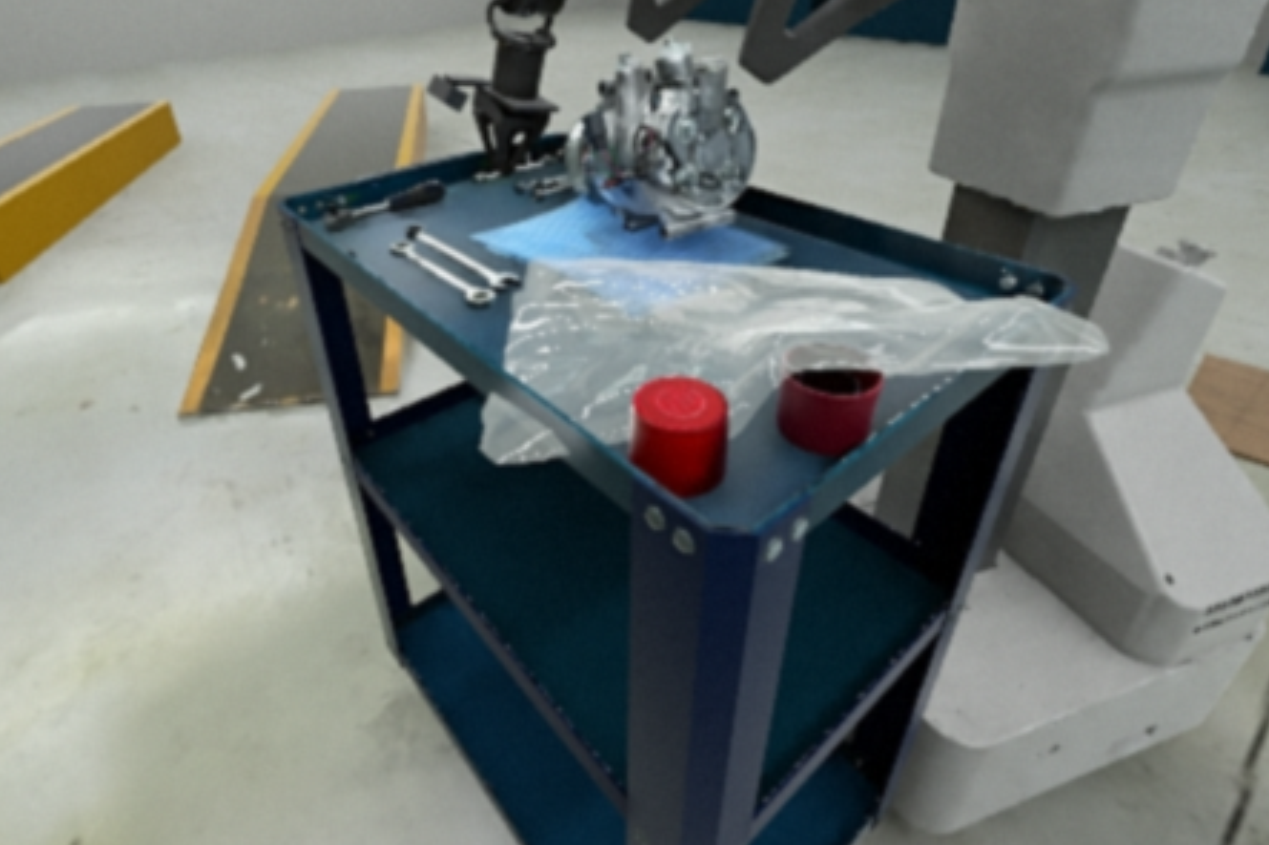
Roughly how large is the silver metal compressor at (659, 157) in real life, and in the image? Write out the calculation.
Real size ≈ 16.8 cm
Edges: (630, 228), (700, 60)
Apparent size = √((700 − 630)² + (228 − 60)²) = 182 px
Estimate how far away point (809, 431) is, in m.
0.399
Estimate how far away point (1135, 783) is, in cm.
95.1
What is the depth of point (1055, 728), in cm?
79.3
